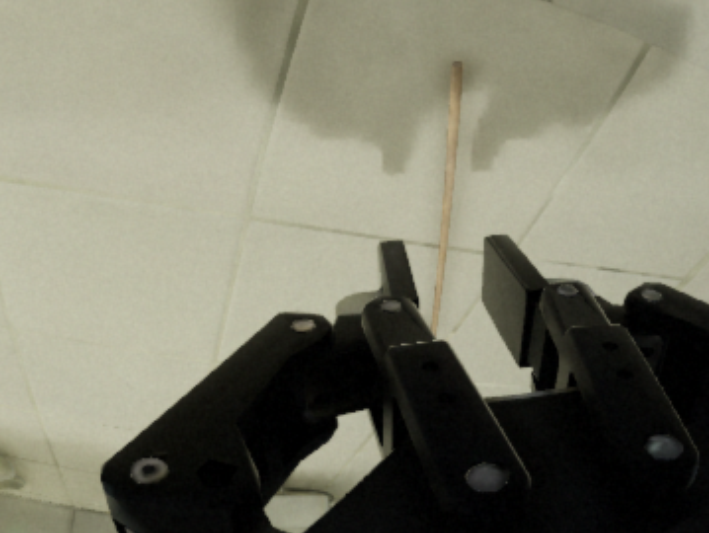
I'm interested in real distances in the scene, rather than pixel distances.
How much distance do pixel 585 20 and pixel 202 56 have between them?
11.8 centimetres

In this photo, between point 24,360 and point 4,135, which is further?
point 24,360

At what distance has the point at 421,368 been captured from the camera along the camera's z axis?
96 millimetres

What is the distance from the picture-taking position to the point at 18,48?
157mm

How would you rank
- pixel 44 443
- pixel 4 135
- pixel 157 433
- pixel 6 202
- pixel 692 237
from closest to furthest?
1. pixel 157 433
2. pixel 4 135
3. pixel 6 202
4. pixel 692 237
5. pixel 44 443

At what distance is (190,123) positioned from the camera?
0.614 ft

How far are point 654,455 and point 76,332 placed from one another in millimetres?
276

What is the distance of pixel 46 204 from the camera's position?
21.1 cm

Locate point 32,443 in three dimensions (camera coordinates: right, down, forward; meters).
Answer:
(-0.241, 0.141, 0.403)

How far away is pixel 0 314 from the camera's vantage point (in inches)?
10.56

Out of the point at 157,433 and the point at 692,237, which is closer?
the point at 157,433

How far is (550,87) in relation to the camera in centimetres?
18.5

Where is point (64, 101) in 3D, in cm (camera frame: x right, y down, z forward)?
(-9.4, -5.2, 17.5)

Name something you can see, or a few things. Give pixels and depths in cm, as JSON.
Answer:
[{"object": "wooden stick", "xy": [453, 111], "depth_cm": 18.6}]

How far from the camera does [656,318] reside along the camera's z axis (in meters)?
0.12

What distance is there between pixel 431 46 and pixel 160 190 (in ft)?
0.35

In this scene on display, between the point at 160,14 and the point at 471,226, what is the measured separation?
14.0 cm

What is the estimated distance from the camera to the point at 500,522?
69 millimetres
